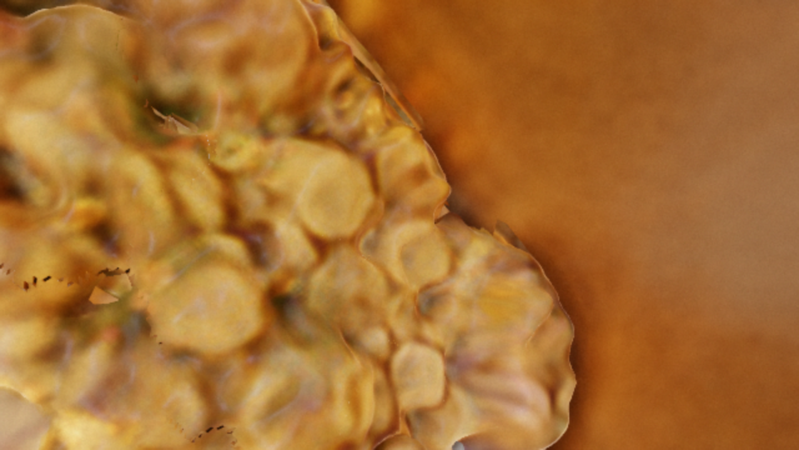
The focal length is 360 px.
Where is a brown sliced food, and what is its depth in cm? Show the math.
Location: (229, 281)
Edges: (126, 262), (358, 384)
Apparent size = sqrt((358 - 126)**2 + (384 - 262)**2) = 262 px
Physical size ~ 7.4 cm
Distance from the camera = focal length * physical size / apparent size = 360 * 7.4 / 262 = 10.2 cm
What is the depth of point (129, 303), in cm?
10.8
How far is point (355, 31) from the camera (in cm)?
13.1
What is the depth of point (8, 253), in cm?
8.9
